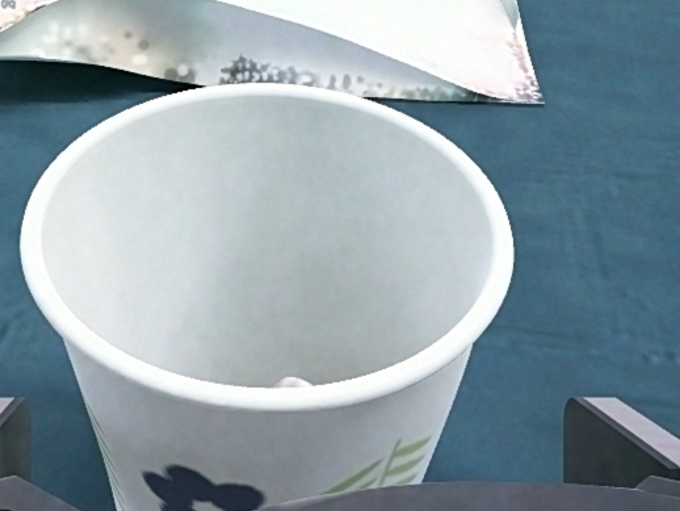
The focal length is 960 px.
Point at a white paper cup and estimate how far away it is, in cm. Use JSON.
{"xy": [192, 304], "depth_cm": 19.4}
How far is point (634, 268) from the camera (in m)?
0.26
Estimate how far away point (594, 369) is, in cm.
23.1
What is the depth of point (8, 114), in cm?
31.8
